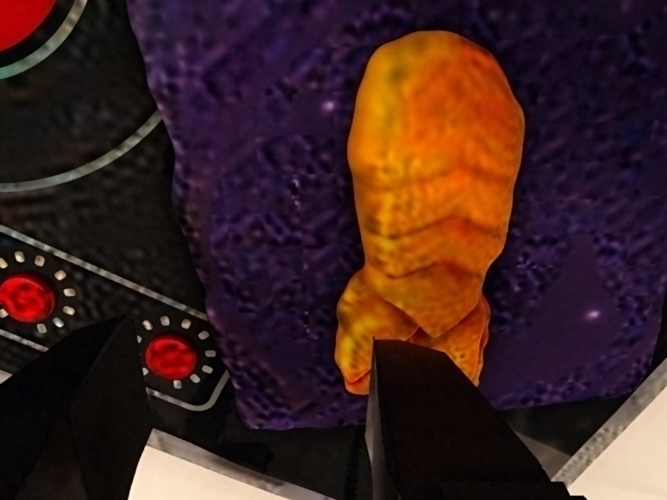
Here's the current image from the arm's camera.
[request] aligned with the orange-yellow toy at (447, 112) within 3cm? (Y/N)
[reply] N.
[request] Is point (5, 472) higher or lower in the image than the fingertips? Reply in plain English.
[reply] Point (5, 472) is lower in the image.
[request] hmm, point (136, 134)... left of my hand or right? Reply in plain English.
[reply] Horizontally, point (136, 134) is offset from the gripper to the left.
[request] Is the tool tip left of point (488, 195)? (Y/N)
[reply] Y.
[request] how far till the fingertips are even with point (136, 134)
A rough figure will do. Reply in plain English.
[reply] To be level with point (136, 134), the gripper must still advance 4cm.
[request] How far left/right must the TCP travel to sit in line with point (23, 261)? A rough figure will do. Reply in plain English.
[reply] Compared with the fingertips, point (23, 261) sits off to the side by 6cm to the left.
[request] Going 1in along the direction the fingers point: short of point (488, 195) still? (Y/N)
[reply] N.
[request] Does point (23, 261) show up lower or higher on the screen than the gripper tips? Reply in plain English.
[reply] In the 2D image, point (23, 261) appears higher than the gripper tips.
